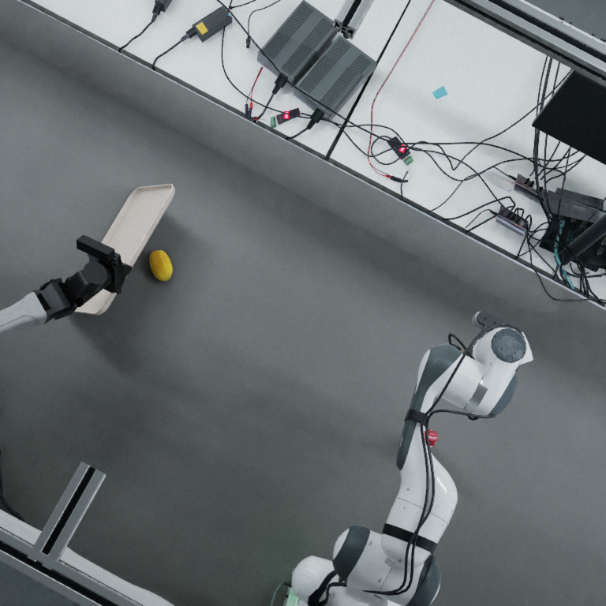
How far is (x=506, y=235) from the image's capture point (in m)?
3.17

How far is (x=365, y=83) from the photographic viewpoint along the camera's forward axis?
128.26 inches

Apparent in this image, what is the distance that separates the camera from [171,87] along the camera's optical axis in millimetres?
3158

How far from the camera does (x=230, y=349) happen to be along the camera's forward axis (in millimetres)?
3020

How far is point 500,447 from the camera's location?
3.03 m

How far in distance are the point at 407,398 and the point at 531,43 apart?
1241 mm

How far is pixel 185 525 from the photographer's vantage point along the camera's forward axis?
9.557 ft

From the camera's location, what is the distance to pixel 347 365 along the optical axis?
304.0cm

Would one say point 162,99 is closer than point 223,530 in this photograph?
No

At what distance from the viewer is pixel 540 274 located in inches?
123.93

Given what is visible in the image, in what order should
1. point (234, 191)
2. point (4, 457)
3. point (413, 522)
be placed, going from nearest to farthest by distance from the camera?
point (413, 522) < point (4, 457) < point (234, 191)

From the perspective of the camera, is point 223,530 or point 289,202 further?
point 289,202

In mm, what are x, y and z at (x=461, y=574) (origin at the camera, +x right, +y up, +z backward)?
(400, -686, -2952)

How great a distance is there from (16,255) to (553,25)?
1.59 meters

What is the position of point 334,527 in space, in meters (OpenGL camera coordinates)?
(0.079, -0.567, -2.947)

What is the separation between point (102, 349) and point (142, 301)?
16.3 centimetres

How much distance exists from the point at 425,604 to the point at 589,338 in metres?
1.13
